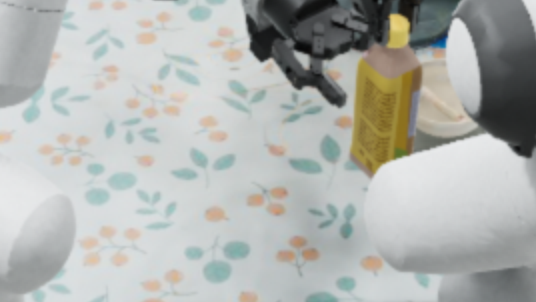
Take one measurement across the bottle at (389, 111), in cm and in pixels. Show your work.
Physical size ≈ 7.0 cm
Edge pixels: (354, 108), (417, 114)
Size in the image = √((417 - 354)² + (114 - 108)²) = 63 px
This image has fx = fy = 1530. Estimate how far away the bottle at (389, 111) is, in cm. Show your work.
Depth = focal length · physical size / size in the image = 1530 · 7.0 / 63 = 170.0 cm
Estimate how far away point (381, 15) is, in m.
1.597
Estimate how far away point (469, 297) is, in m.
1.391
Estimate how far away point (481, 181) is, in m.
1.223
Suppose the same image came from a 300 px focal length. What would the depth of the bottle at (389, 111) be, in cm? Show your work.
Depth = focal length · physical size / size in the image = 300 · 7.0 / 63 = 33.3 cm
